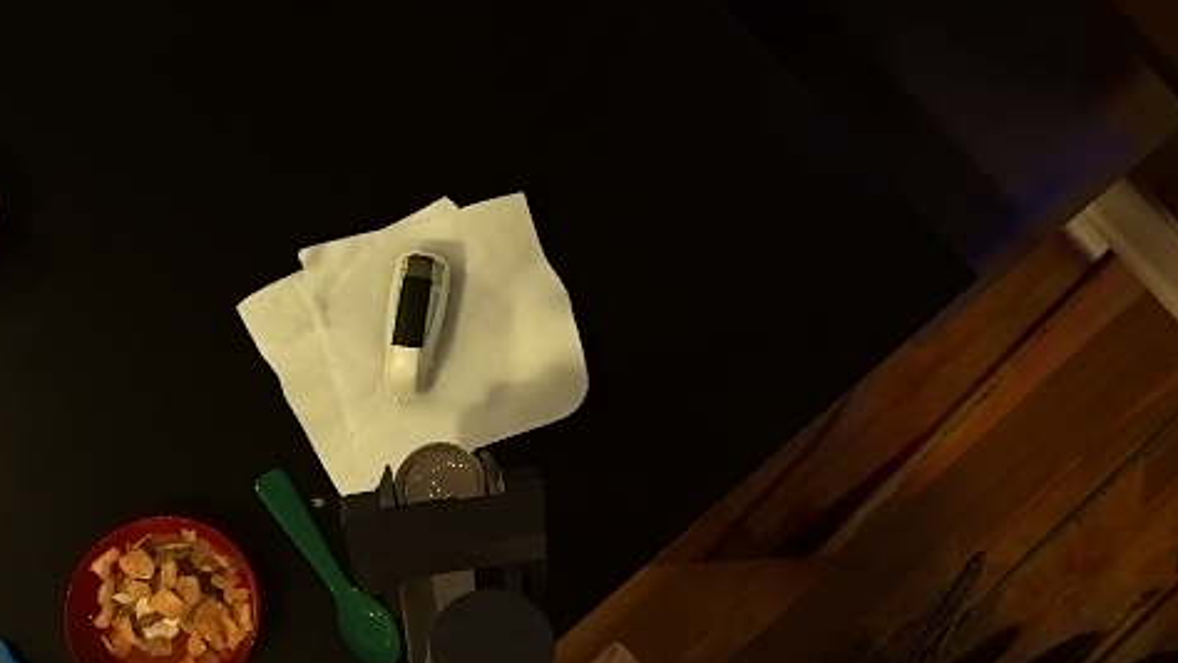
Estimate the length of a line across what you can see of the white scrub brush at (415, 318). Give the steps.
Physical size: about 10.8 cm
Endpoints: (404, 399), (425, 248)
Size in pixels = sqrt((425 - 404)^2 + (399 - 248)^2) = 152 px
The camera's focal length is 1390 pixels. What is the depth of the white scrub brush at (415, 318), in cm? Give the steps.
Depth = focal length * physical size / size in pixels = 1390 * 10.8 / 152 = 98.8 cm
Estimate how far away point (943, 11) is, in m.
1.373
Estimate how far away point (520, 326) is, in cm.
97.2
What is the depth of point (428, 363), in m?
0.937
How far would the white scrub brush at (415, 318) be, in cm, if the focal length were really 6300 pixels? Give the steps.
Depth = focal length * physical size / size in pixels = 6300 * 10.8 / 152 = 447.6 cm
